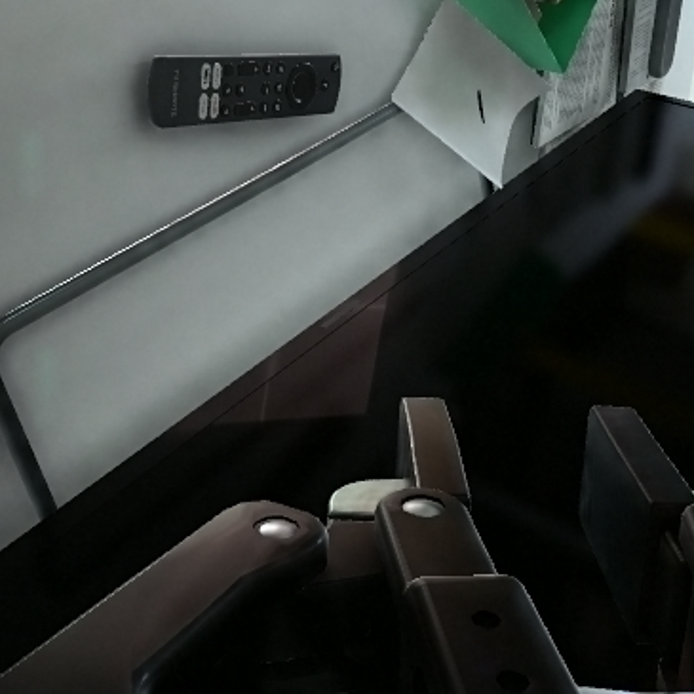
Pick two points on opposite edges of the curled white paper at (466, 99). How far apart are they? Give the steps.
True span ≈ 9.2 cm
Opposite edges: (437, 136), (509, 47)
Span in pixels = √((509 − 437)² + (136 − 47)²) = 114 px
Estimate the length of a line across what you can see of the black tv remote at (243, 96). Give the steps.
True span ≈ 3.8 cm
Opposite edges: (243, 55), (244, 121)
Span in pixels = √((244 − 243)² + (121 − 55)²) = 66 px
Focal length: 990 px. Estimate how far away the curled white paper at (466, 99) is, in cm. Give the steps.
Depth = focal length × true span ÷ span in pixels = 990 × 9.2 ÷ 114 = 79.9 cm
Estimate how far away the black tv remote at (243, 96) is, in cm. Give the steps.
Depth = focal length × true span ÷ span in pixels = 990 × 3.8 ÷ 66 = 57.0 cm
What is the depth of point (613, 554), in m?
0.149
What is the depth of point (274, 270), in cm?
67.4
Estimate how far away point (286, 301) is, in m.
0.695
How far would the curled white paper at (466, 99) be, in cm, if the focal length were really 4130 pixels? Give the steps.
Depth = focal length × true span ÷ span in pixels = 4130 × 9.2 ÷ 114 = 333.3 cm
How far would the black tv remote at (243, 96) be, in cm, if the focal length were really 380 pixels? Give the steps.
Depth = focal length × true span ÷ span in pixels = 380 × 3.8 ÷ 66 = 21.9 cm
